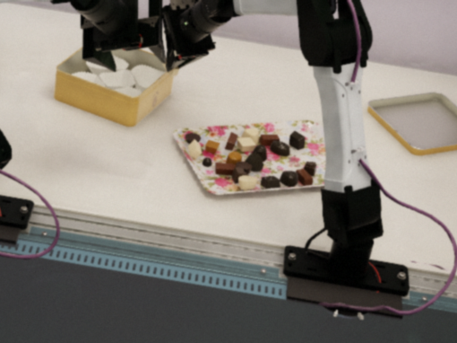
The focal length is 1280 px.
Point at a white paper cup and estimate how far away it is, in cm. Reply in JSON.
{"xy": [120, 75], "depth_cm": 244.6}
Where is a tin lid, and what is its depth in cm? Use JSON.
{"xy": [421, 135], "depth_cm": 244.5}
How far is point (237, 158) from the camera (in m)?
2.258
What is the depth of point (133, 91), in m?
2.390
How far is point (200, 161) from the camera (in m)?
2.274
